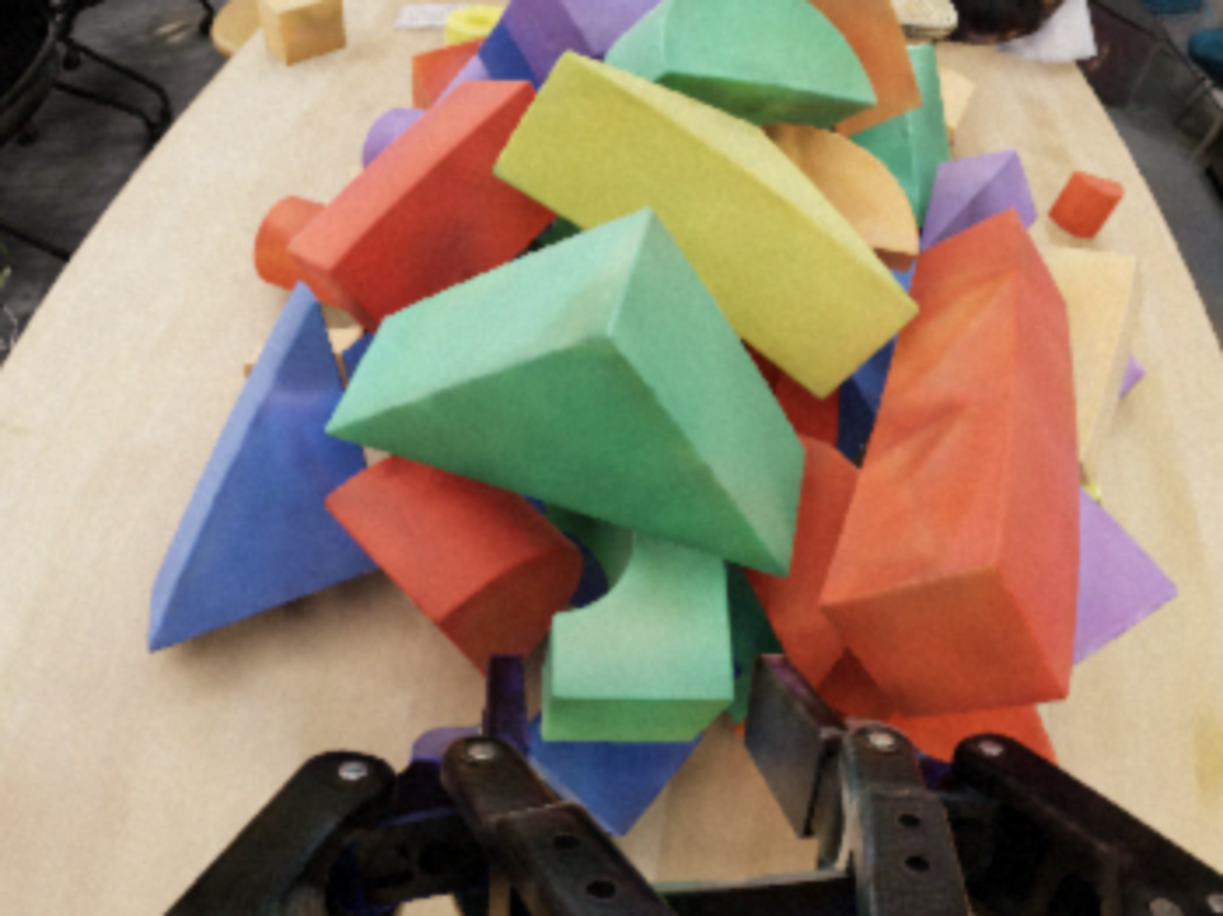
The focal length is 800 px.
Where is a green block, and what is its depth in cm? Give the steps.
Pixel: (592, 690)
Edge pixels: (552, 622), (730, 622)
Size in pixels = 730 - 552 = 178 px
Actual size ~ 3.7 cm
Depth = focal length * actual size / size in pixels = 800 * 3.7 / 178 = 16.6 cm
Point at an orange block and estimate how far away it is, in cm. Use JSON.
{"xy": [295, 36], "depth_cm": 35.2}
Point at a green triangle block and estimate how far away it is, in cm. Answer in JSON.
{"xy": [606, 368], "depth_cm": 12.7}
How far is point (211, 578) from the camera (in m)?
0.202
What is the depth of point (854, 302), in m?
0.178
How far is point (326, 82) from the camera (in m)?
0.360
